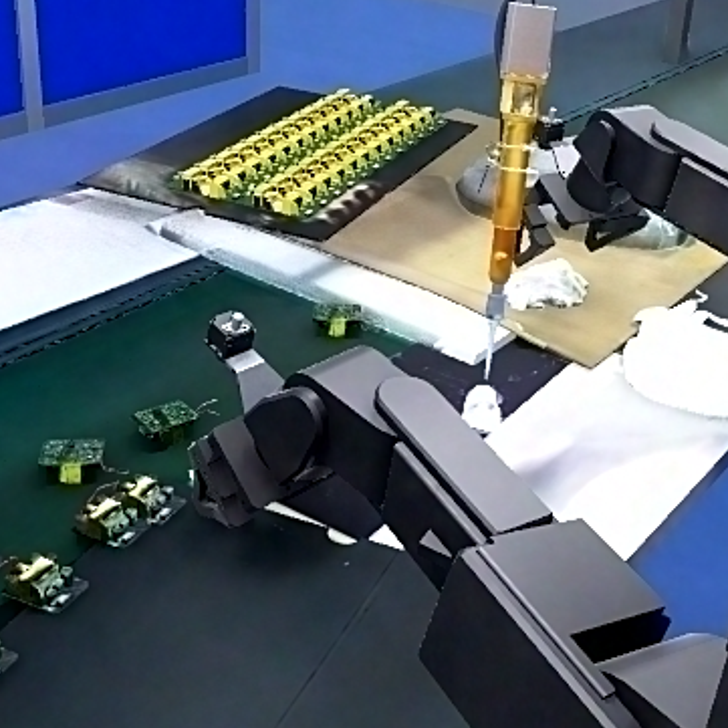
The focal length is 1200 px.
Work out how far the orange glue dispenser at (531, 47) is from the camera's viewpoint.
The orange glue dispenser at (531, 47) sits about 889 mm away.
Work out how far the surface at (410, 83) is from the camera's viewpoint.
The surface at (410, 83) sits about 2022 mm away.
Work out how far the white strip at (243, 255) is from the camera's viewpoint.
The white strip at (243, 255) sits about 1347 mm away.
